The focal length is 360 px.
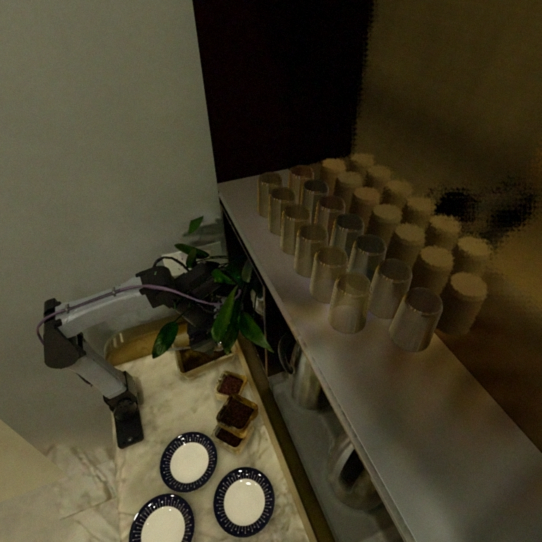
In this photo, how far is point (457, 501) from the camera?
0.425m

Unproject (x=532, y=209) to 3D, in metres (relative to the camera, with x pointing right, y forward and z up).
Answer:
(0.283, 0.389, 0.066)

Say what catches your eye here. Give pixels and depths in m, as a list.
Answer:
- glass [357,303]: 0.555 m
- green leafy plant [226,323]: 0.728 m
- small square container [229,442]: 0.974 m

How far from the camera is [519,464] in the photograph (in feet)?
1.486

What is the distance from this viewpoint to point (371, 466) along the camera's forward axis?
0.454m

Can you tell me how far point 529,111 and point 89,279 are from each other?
1.029m

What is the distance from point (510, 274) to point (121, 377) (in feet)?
2.938

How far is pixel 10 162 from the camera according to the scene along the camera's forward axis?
0.759 meters

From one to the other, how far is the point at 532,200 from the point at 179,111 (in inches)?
28.01

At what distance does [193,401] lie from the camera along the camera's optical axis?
1092 mm

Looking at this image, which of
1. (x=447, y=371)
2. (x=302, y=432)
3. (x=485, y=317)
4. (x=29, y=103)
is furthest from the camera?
(x=302, y=432)

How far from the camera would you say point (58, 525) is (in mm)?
1511

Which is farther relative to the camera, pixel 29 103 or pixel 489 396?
pixel 29 103

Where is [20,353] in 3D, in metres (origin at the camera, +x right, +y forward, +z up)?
(-0.761, 1.095, -0.252)

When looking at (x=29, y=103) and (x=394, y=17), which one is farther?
(x=29, y=103)

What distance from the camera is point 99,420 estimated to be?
1.462 m

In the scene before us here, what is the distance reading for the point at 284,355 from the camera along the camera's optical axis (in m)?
0.759

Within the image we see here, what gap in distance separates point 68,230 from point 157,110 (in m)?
0.375
